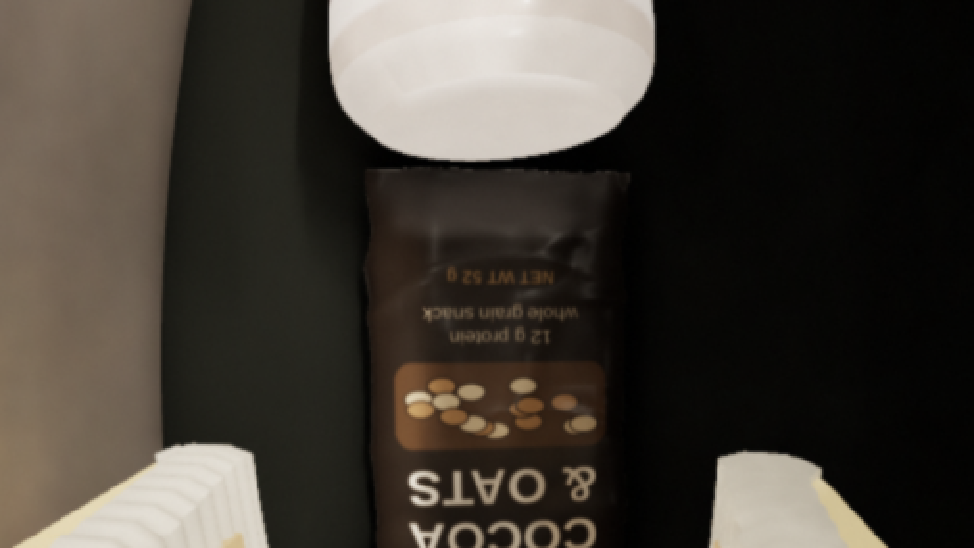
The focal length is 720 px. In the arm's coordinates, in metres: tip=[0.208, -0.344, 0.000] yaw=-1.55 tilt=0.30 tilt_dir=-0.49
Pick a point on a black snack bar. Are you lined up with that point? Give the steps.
Black snack bar: pixel (517, 545)
Where the gripper would land: (473, 447)
Error right in the image ≈ 0.010 m
Error up in the image ≈ -0.023 m
Image right, in the arm's axes = (cos(yaw), sin(yaw)) = (cos(-1.55), sin(-1.55)) = (0.021, -1.000)
Image up, in the arm's axes = (-sin(yaw), cos(yaw)) = (1.000, 0.021)
Move = error right * image right + error up * image up = 0.010 * (0.021, -1.000) + (-0.023) * (1.000, 0.021) = (-0.023, -0.010) m
Target = tip + move = (0.208, -0.344) + (-0.023, -0.010) = (0.185, -0.354) m
Length of the move = sqrt((-0.023)^2 + (-0.010)^2) = 0.025 m
Lined up (within 0.02 m)? 0.025 >= 0.02, so no
